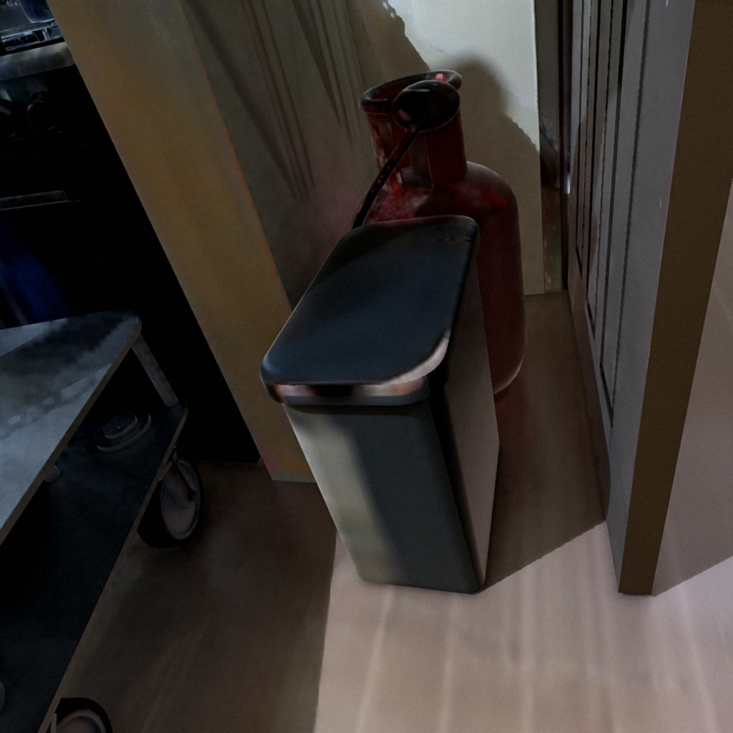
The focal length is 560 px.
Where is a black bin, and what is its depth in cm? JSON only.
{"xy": [371, 394], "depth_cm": 54.7}
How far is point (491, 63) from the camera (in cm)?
108.4
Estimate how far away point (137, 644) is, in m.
0.862
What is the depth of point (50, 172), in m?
0.772
